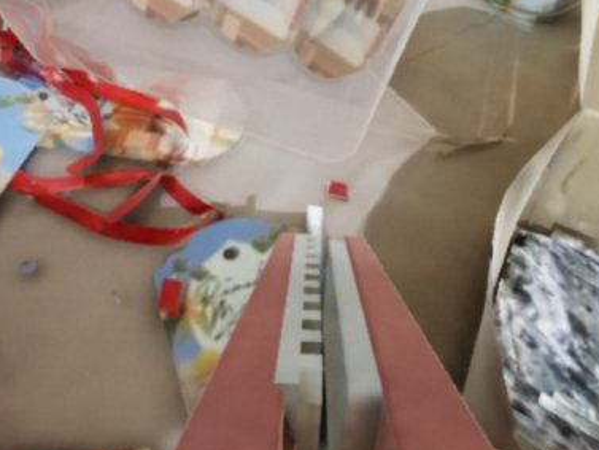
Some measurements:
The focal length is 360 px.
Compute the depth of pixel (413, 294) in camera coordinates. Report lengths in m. about 0.130 metres
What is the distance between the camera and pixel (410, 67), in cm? about 20.9 centimetres
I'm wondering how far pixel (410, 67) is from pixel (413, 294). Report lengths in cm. about 13.9 centimetres
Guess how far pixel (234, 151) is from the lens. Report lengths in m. about 0.165 metres
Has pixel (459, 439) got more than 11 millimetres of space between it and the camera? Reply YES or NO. YES
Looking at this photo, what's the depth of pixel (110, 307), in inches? about 4.8 inches
